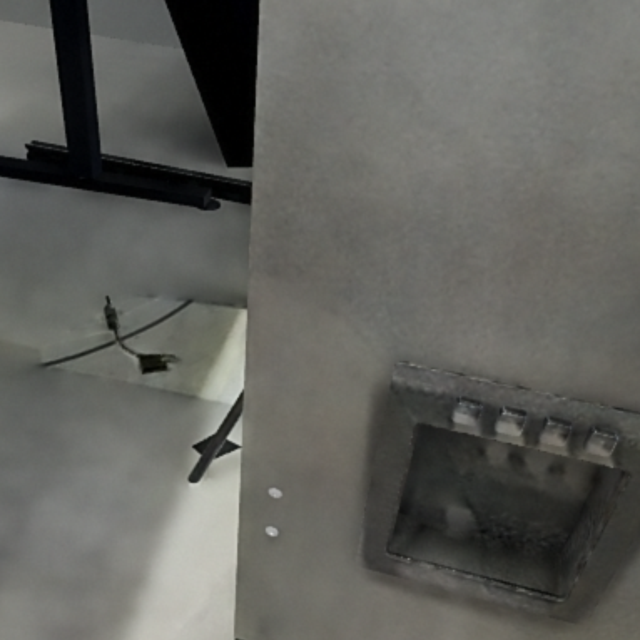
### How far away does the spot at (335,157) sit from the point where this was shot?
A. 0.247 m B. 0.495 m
A. 0.247 m

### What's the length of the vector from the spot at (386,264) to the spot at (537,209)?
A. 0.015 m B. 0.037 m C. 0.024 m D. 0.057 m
D. 0.057 m

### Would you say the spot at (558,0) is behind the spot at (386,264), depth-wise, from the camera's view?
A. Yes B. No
B. No

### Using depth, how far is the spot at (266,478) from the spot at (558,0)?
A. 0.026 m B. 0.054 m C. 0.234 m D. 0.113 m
C. 0.234 m

